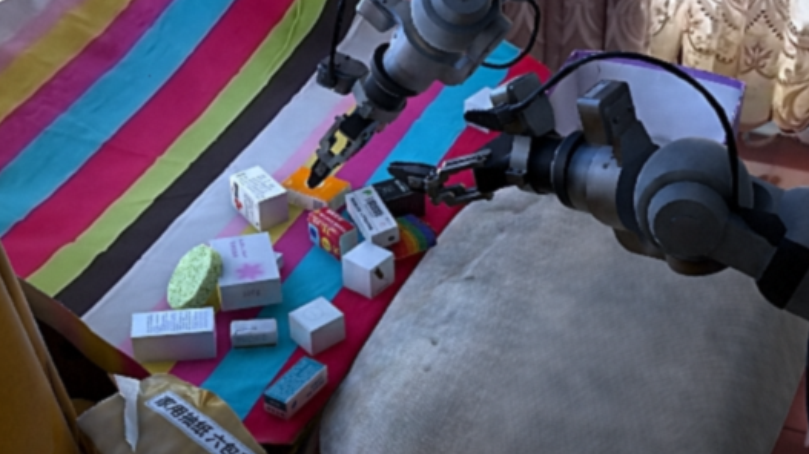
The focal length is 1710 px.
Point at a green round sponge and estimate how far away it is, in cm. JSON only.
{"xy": [181, 295], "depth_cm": 184.9}
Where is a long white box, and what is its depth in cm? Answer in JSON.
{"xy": [191, 328], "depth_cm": 178.9}
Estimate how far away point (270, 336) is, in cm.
181.4
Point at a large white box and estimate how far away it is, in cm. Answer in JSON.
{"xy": [255, 264], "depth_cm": 186.1}
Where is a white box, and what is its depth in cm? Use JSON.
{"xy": [358, 207], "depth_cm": 192.9}
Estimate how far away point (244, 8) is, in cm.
233.4
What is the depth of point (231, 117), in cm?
219.5
